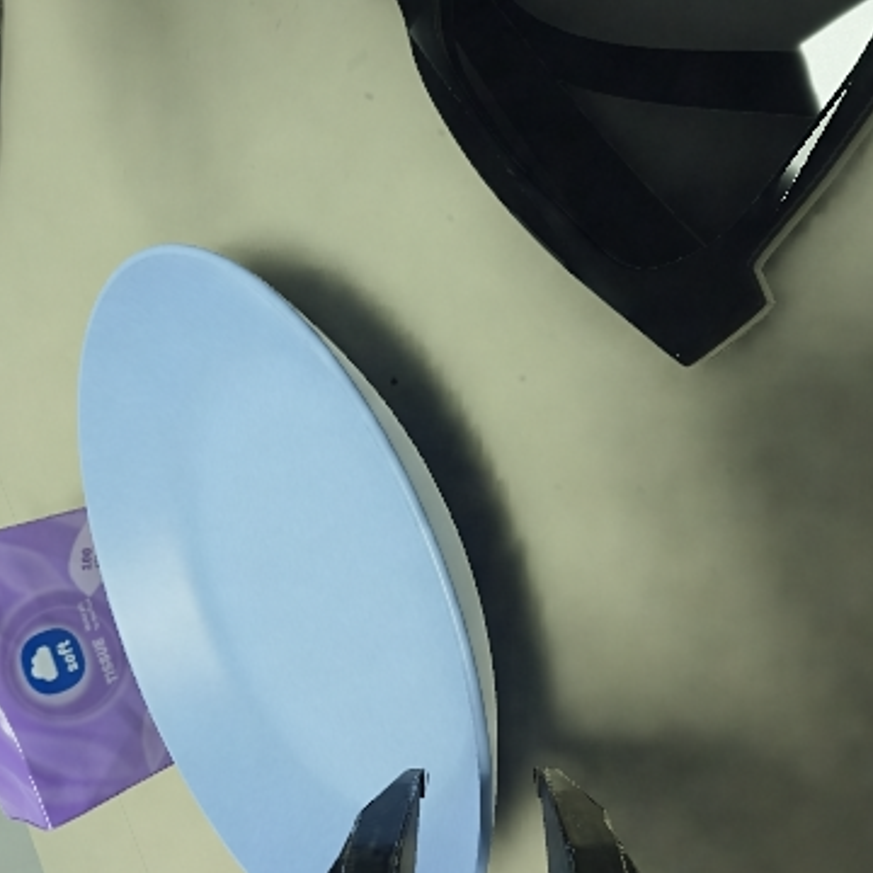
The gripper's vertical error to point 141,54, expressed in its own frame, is 14.2cm up.
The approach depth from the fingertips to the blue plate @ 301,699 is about 7.5cm.
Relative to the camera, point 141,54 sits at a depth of 18.6cm.
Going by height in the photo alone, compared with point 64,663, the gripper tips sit lower.
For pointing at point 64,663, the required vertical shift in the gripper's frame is down.
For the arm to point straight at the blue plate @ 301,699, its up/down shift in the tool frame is 4.1cm down.
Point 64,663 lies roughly 22.5cm from the fingertips.
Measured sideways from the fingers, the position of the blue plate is 5.5cm to the left.
